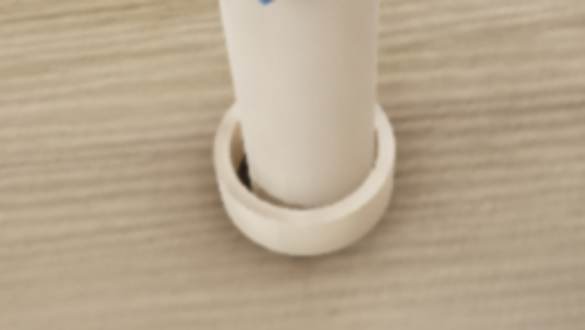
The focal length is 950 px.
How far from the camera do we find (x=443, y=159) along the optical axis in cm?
23.8

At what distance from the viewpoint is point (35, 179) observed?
0.242 m

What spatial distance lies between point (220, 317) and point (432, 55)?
0.093 metres

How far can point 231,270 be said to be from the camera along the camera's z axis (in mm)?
225

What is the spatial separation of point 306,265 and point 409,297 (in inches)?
1.01

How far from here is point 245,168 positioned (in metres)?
0.240

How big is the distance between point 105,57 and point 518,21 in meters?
0.114

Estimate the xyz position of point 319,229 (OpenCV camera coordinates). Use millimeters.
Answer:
(6, 15, 215)

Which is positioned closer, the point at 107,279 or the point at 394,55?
the point at 107,279

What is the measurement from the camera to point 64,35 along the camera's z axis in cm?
26.7

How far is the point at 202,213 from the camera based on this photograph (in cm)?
23.3

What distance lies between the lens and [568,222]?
22.6 cm

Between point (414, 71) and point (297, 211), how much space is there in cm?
6.2

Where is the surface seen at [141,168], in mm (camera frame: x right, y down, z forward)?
(-38, 1, 242)

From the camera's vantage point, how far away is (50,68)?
261 millimetres

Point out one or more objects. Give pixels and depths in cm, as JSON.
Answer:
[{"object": "wooden ring", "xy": [355, 218], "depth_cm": 21.7}]

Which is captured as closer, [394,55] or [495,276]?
[495,276]
